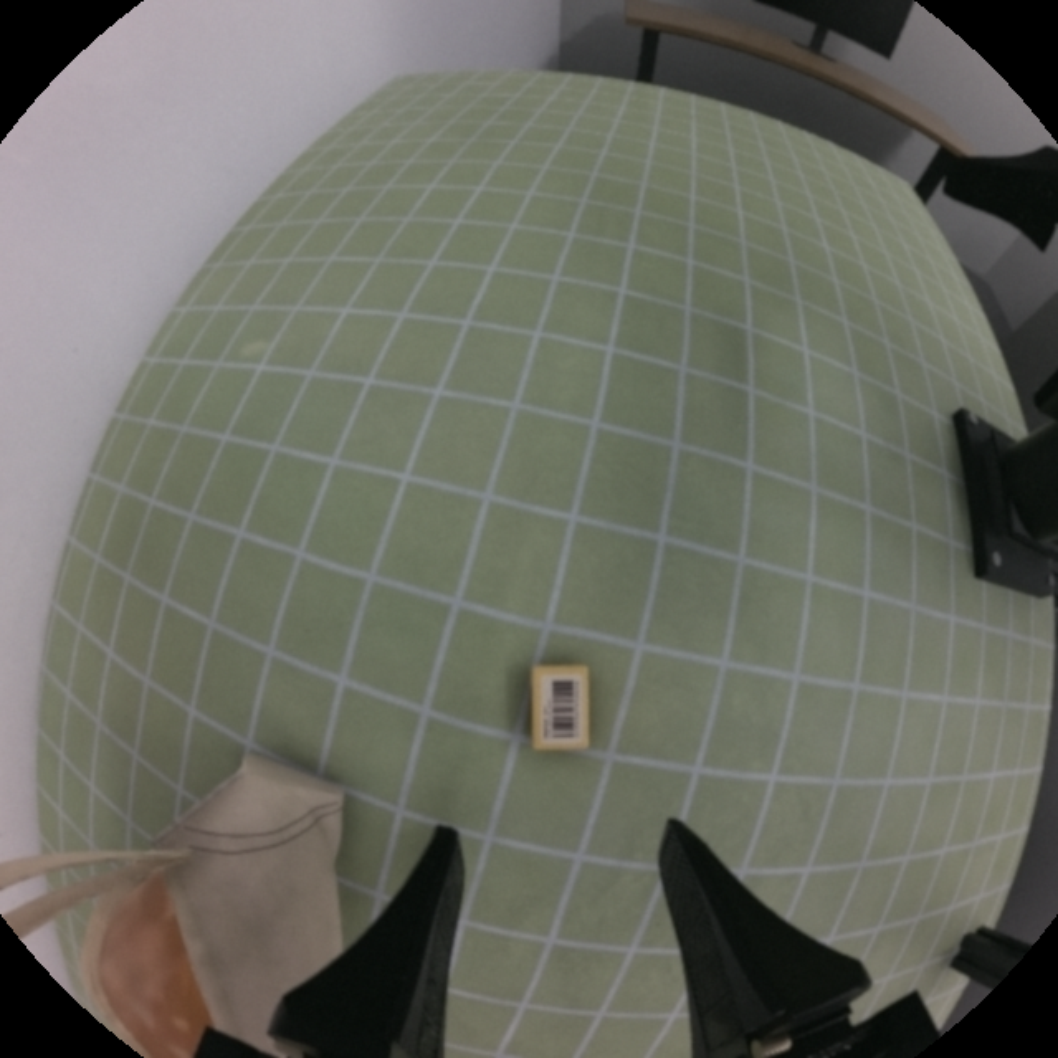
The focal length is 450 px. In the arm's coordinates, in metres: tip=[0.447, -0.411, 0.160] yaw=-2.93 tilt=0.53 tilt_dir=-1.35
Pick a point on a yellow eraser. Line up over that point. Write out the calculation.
Yellow eraser: at (567, 728)
Spot straight below the gripper: (552, 784)
Error right in the picture ≈ 0.005 m
Error up in the picture ≈ 0.027 m
Picture right, in the arm's axes = (cos(yaw), sin(yaw)) = (cos(-2.93), sin(-2.93)) = (-0.978, -0.210)
Picture up, in the arm's axes = (-sin(yaw), cos(yaw)) = (0.210, -0.978)
Move = error right * picture right + error up * picture up = 0.005 * (-0.978, -0.210) + 0.027 * (0.210, -0.978) = (0.001, -0.027) m
Target = tip + move = (0.447, -0.411) + (0.001, -0.027) = (0.448, -0.438) m
Distance to move = sqrt(0.001^2 + (-0.027)^2) = 0.027 m
Lined up before the move (within 0.02 m)? 0.027 >= 0.02, so no
